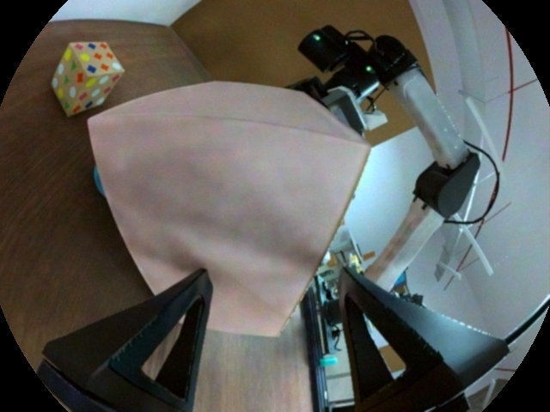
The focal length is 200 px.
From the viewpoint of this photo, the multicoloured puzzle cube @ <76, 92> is 9.9 cm away.
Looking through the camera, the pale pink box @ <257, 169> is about 6.1 cm away.
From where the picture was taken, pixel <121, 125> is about 5.0 cm away.
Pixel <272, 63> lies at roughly 52.1 cm from the camera.
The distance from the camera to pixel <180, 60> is 38.5 cm.
